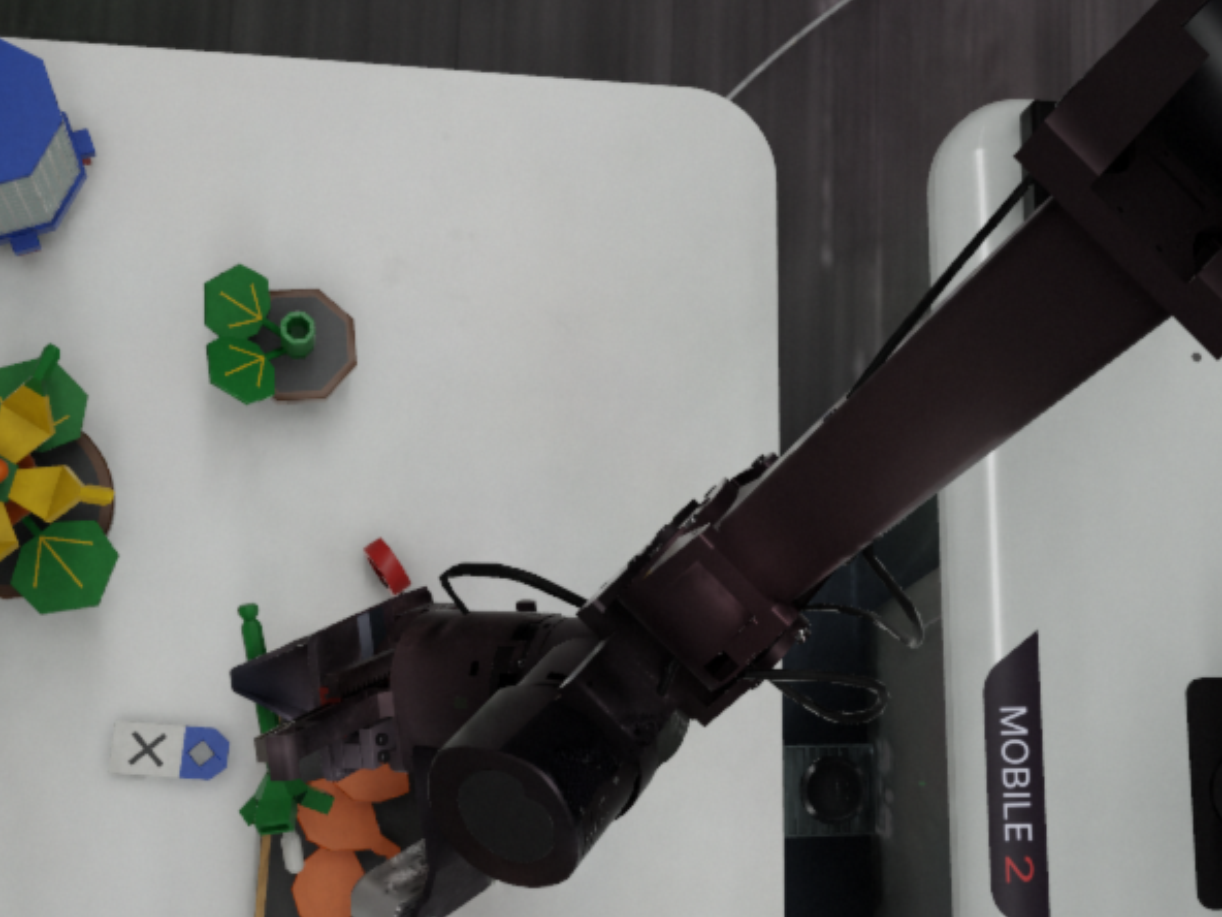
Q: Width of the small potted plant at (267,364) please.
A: Roughly 6.6 cm
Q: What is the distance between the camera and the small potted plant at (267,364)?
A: Roughly 88.5 cm
